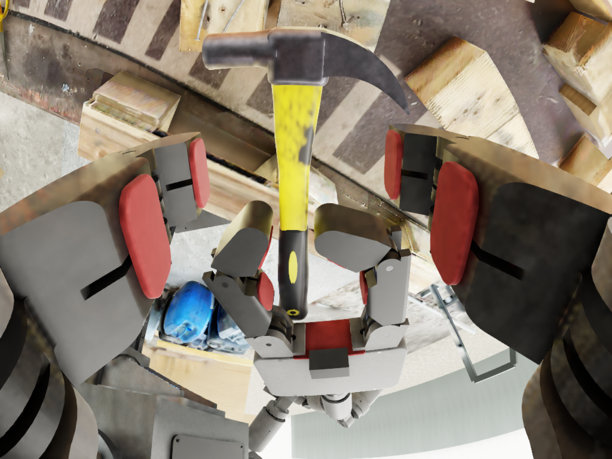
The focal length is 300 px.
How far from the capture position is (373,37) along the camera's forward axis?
224 millimetres

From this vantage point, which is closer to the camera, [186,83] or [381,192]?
[186,83]

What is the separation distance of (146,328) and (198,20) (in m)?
0.68

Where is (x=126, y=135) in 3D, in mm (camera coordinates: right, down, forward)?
(-195, -102, 269)

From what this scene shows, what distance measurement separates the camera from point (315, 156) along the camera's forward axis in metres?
0.40

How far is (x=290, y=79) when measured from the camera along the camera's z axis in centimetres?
15.1

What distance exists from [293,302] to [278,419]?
565mm

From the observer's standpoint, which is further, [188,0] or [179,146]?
[188,0]

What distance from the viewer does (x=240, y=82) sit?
31.8cm

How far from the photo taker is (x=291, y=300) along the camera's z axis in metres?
0.31

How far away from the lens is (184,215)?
13.3cm

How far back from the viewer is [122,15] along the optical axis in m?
0.23

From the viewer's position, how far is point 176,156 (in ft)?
0.40

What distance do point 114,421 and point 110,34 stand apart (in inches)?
19.30

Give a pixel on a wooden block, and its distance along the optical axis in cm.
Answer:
(578, 47), 20.3 cm

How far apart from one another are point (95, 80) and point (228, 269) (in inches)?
12.68

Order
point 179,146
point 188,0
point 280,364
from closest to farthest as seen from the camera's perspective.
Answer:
point 179,146
point 188,0
point 280,364

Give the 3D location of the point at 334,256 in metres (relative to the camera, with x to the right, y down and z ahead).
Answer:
(0.022, 0.020, 0.220)
